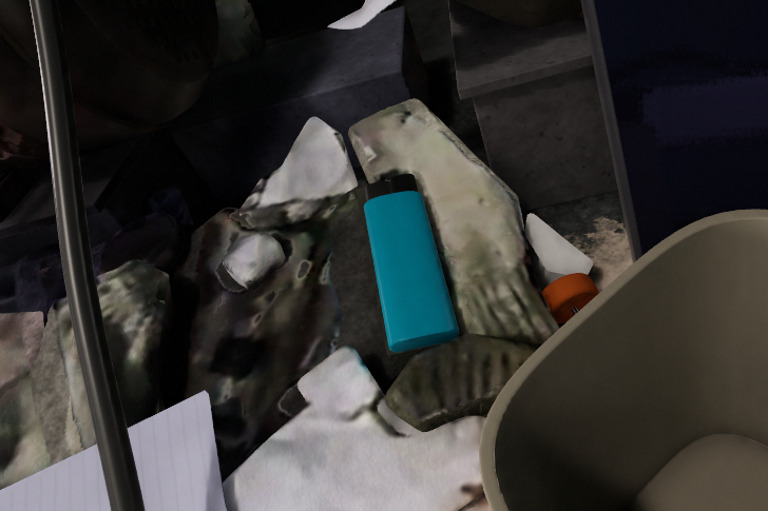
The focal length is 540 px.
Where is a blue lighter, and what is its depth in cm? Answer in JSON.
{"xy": [410, 283], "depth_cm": 19.8}
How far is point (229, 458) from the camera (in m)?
0.209
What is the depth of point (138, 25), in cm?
24.3
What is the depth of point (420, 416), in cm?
18.0
